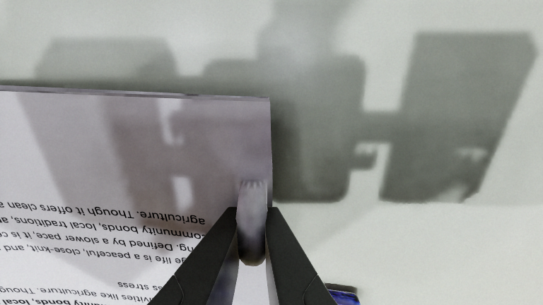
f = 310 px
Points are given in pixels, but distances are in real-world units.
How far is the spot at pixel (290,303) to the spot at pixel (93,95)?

Approximately 3.2in.

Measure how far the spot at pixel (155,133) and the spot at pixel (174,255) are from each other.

Approximately 2.3in.

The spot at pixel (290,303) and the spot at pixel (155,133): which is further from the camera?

The spot at pixel (155,133).

